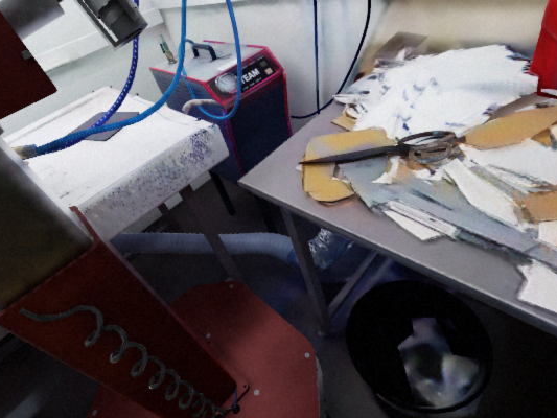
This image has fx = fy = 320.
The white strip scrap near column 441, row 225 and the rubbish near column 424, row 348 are 52.1cm apart.
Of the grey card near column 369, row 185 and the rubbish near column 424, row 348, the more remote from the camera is the rubbish.
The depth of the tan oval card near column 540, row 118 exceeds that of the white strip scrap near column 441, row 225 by 9.6cm.
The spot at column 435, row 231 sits 48.5cm from the camera.
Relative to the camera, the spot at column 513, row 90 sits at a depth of 63.3cm.
